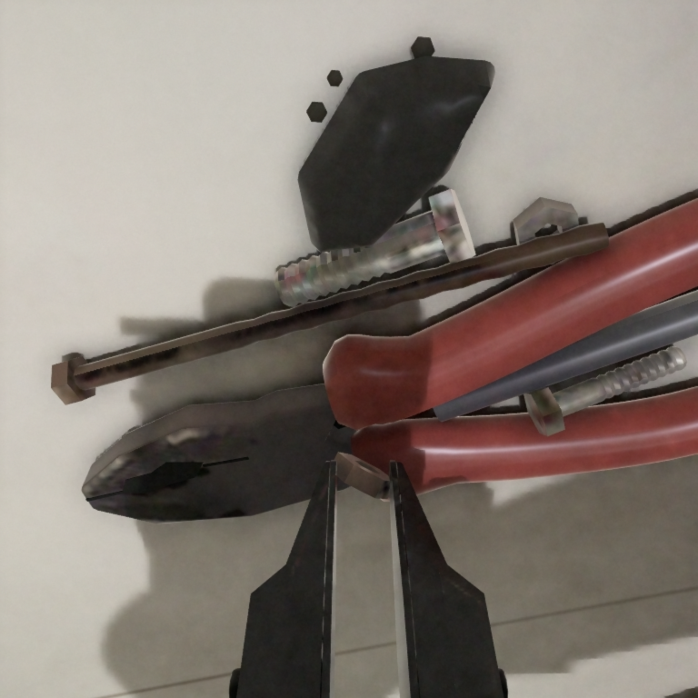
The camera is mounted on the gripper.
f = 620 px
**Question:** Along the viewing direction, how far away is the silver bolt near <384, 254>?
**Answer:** 0.109 m.

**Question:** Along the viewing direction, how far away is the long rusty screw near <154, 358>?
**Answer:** 0.126 m.

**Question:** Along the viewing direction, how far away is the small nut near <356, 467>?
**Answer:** 0.121 m.

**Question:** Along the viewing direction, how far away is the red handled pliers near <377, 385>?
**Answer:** 0.123 m.

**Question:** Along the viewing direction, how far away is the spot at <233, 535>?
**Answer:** 0.176 m.

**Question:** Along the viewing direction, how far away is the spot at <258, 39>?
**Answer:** 0.097 m.

